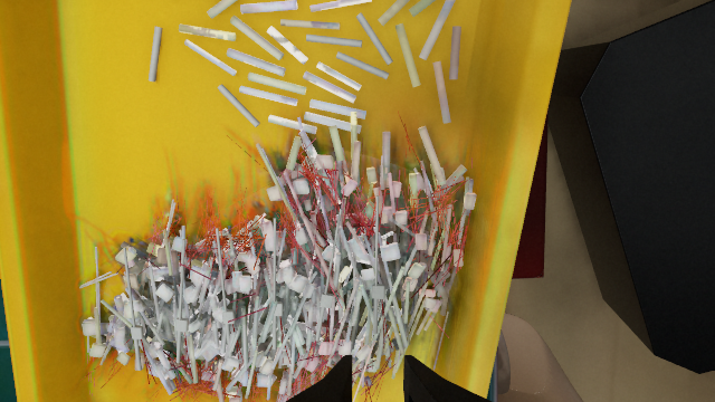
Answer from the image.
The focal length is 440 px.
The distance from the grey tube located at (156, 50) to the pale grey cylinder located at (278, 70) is 2.5 inches.
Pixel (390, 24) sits 8.3 inches from the camera.
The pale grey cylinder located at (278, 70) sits 8.6 inches from the camera.
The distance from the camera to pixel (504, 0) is 7.7 inches.
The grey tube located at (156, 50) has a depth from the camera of 8.8 inches.
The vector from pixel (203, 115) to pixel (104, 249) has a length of 4.1 inches.
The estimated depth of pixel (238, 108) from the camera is 8.9 inches.
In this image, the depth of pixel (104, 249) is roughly 10.2 inches.
